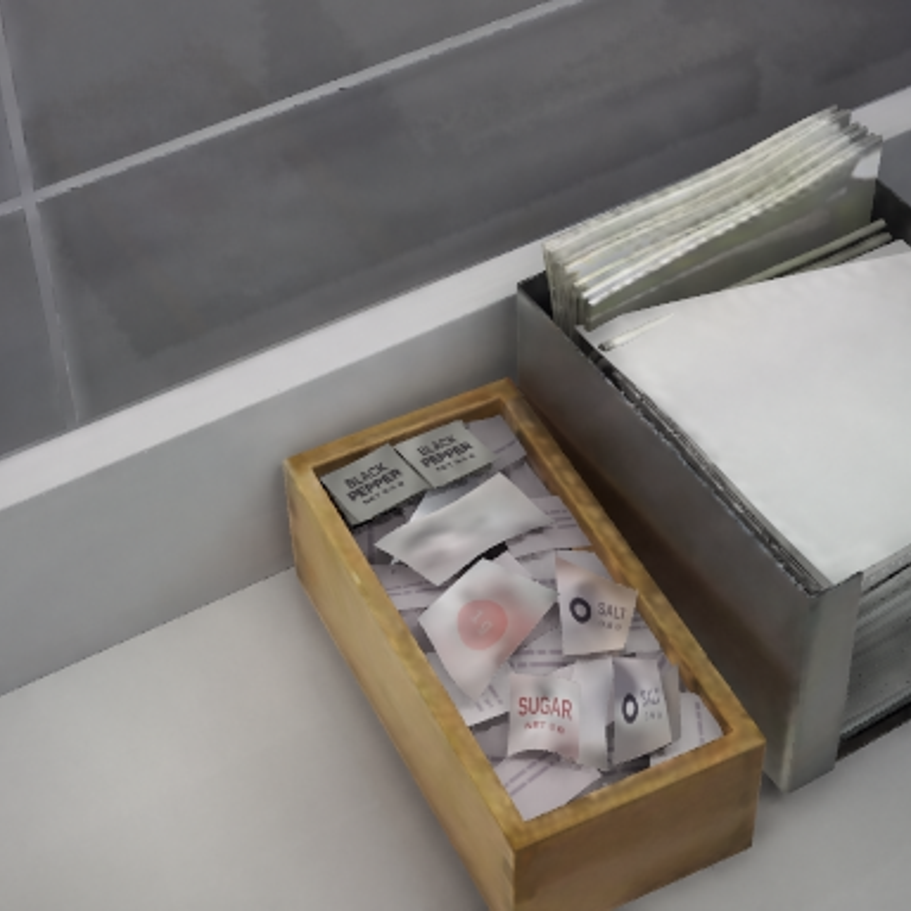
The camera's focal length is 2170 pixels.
1. Any idea how wide the salt packet near x=603, y=613 is?
[1] 16.2 centimetres
[2] 8.7 centimetres
[3] 2.5 centimetres
[4] 4.6 centimetres
3
